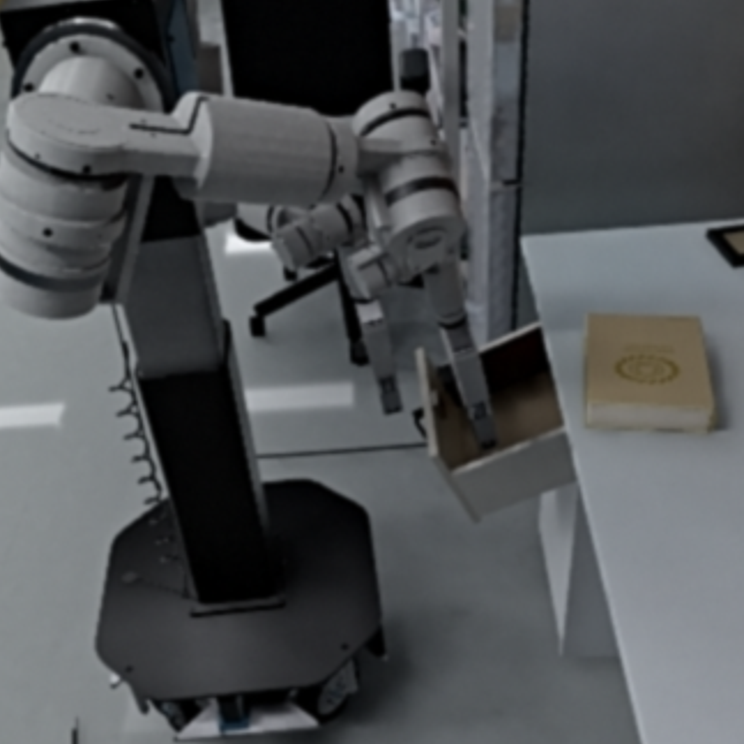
Does the tan hardcover book at (629, 388) fit in 1 ft of space side to side? (yes/no)
Answer:
yes
